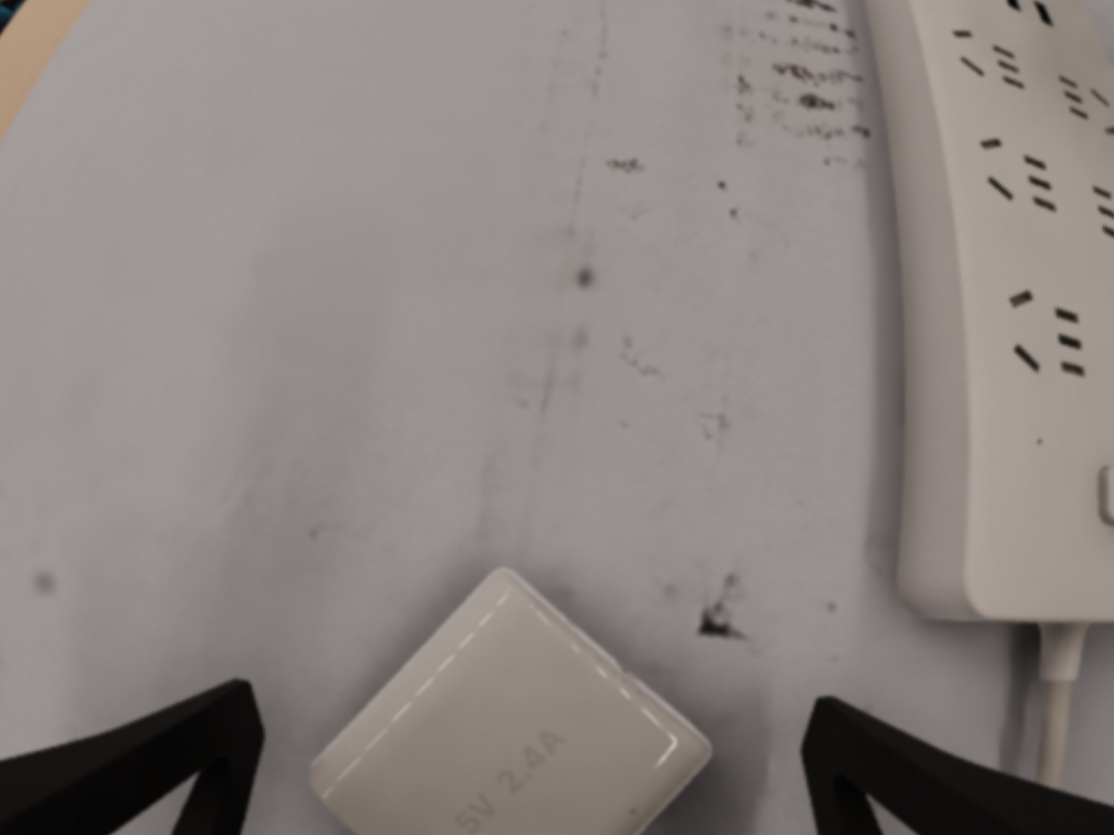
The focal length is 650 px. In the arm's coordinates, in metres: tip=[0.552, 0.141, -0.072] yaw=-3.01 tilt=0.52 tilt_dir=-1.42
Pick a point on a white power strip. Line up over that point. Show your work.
White power strip: at (1013, 489)
Where the gripper would land: (533, 714)
Error right in the picture ~ 0.090 m
Error up in the picture ~ 0.042 m
Picture right, in the arm's axes = (cos(yaw), sin(yaw)) = (cos(-3.01), sin(-3.01)) = (-0.991, -0.131)
Picture up, in the arm's axes = (-sin(yaw), cos(yaw)) = (0.131, -0.991)
Move = error right * picture right + error up * picture up = 0.090 * (-0.991, -0.131) + 0.042 * (0.131, -0.991) = (-0.084, -0.053) m
New position = tip + move = (0.552, 0.141) + (-0.084, -0.053) = (0.468, 0.088) m
Distance to move = sqrt((-0.084)**2 + (-0.053)**2) = 0.099 m
Lined up before the move (within 0.02 m)? 0.099 >= 0.02, so no
